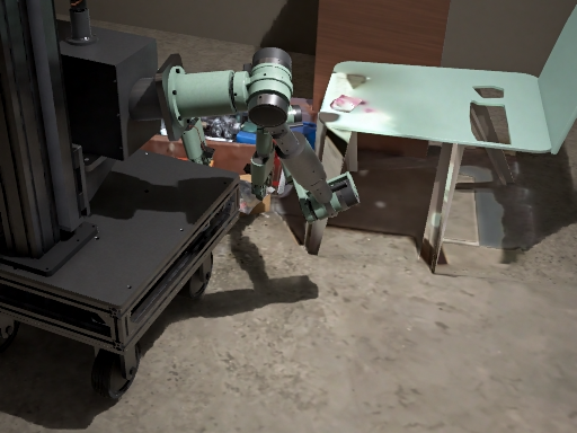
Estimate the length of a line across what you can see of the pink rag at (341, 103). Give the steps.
Real span ≈ 6.6 cm
Edge pixels: (332, 101), (355, 107)
Span in the image = √((355 - 332)² + (107 - 101)²) = 24 px
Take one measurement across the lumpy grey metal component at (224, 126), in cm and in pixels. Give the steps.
Real span ≈ 12.0 cm
Edge pixels: (206, 126), (240, 126)
Span in the image = 240 - 206 = 34 px
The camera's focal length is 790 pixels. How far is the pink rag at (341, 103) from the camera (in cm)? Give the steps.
Depth = focal length · real span / span in the image = 790 · 6.6 / 24 = 217.2 cm
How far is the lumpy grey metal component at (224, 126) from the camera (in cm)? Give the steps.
Depth = focal length · real span / span in the image = 790 · 12.0 / 34 = 278.8 cm
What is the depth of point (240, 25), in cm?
368.8
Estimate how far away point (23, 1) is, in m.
1.431
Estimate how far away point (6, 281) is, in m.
1.678
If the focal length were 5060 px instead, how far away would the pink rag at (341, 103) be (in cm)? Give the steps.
Depth = focal length · real span / span in the image = 5060 · 6.6 / 24 = 1391.5 cm
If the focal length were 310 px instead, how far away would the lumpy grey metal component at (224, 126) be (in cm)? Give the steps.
Depth = focal length · real span / span in the image = 310 · 12.0 / 34 = 109.4 cm
